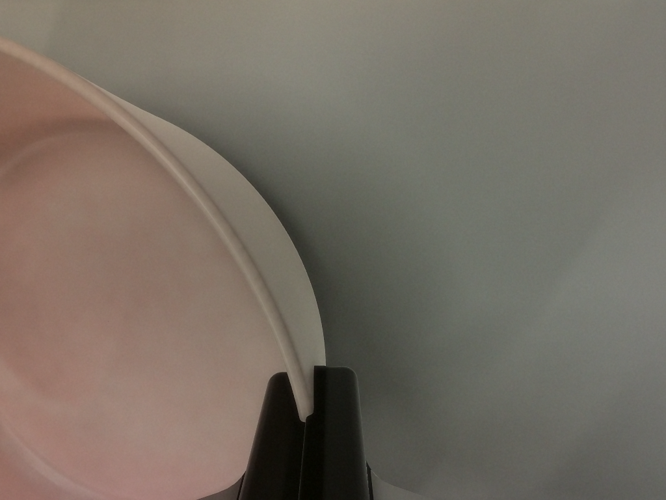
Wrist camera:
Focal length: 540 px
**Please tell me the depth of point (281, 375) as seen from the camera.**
3.0 inches

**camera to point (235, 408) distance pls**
4.6 inches

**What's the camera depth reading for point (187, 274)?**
4.5 inches

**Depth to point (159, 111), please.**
4.7 inches

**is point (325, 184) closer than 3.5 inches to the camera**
nope

